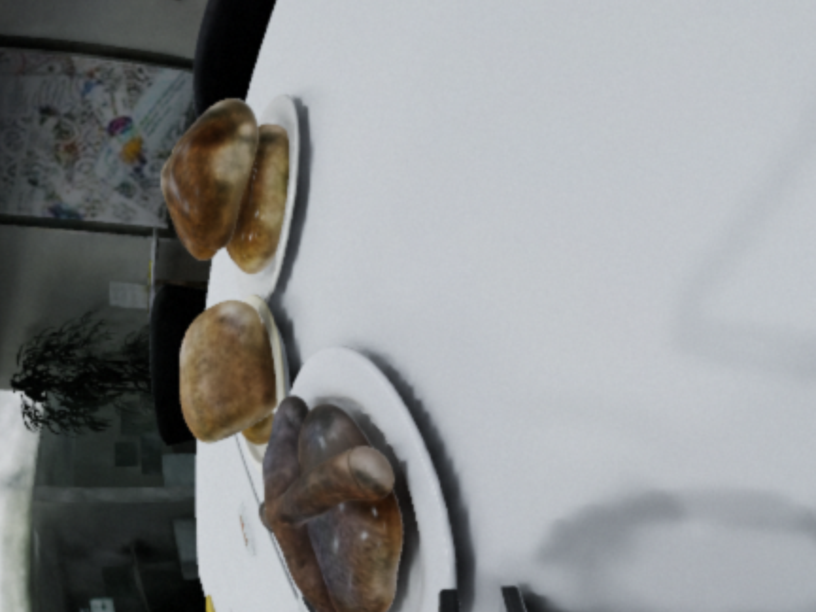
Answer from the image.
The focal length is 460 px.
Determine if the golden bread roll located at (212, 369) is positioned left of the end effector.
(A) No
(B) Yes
(B) Yes
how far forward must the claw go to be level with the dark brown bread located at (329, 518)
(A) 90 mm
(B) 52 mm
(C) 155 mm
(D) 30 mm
(B) 52 mm
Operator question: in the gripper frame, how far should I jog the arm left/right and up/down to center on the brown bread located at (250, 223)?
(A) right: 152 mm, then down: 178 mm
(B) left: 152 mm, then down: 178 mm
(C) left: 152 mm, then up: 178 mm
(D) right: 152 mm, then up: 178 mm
(C) left: 152 mm, then up: 178 mm
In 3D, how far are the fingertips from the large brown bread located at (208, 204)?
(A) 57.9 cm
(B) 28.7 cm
(B) 28.7 cm
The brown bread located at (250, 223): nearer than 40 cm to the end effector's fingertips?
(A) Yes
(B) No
(A) Yes
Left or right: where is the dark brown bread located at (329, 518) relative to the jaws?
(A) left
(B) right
(A) left
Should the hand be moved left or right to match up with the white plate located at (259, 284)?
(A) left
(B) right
(A) left
